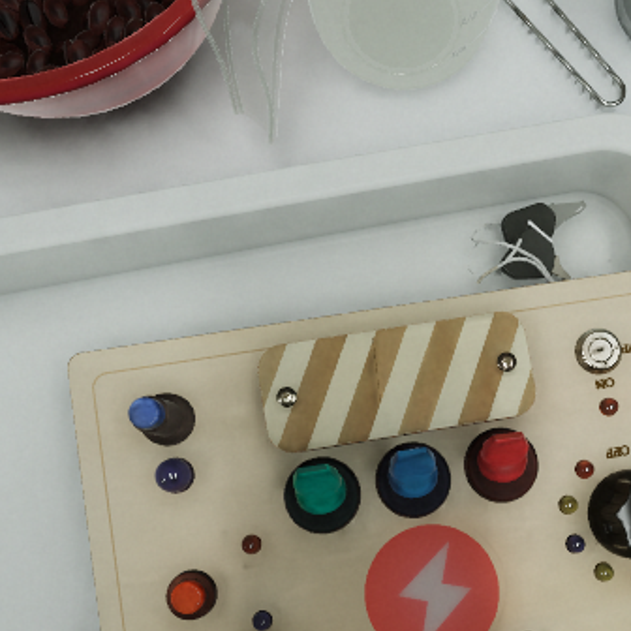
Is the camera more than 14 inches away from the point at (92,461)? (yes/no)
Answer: No
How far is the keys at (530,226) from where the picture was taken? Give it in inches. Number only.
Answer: 8.4
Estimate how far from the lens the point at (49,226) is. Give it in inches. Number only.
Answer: 8.2
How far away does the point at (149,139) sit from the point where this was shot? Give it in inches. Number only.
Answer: 9.7
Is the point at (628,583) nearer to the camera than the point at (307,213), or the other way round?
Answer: point at (628,583)
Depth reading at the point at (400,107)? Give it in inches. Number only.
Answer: 9.5
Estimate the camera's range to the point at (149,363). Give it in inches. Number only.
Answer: 7.4
